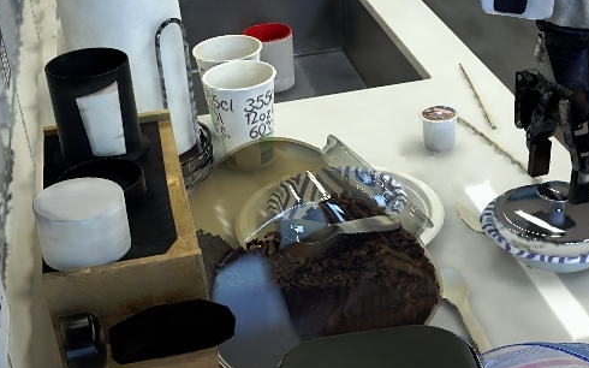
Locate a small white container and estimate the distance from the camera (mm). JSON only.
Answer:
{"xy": [95, 211], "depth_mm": 739}

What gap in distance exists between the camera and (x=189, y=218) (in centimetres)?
81.1

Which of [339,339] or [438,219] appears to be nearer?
[339,339]

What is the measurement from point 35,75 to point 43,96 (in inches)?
1.52

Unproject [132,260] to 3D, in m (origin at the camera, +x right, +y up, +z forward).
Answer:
(-0.115, -0.055, 0.750)

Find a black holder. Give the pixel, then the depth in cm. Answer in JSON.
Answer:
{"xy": [105, 129], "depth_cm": 87.1}

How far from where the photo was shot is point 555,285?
1017 millimetres

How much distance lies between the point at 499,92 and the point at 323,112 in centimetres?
24.2

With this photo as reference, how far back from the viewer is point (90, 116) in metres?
0.863

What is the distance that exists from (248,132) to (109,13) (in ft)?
0.715

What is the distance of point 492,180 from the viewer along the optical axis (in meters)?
1.209

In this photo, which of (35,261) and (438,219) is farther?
(438,219)

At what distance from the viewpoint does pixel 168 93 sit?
120.5 centimetres

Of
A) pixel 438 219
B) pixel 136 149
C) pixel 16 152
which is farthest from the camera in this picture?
pixel 438 219

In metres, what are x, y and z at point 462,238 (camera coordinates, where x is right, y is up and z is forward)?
(0.179, -0.058, 1.106)

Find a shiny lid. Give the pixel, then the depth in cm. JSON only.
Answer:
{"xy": [528, 230], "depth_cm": 101.0}

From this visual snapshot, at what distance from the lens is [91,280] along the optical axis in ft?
2.441

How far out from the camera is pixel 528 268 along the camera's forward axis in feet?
3.432

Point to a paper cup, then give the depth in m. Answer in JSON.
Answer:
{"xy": [248, 111], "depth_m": 1.233}

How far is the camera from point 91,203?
2.454 feet

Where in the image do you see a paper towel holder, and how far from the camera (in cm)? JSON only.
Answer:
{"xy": [200, 143], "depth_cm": 124.6}

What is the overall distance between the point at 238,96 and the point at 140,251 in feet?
1.555
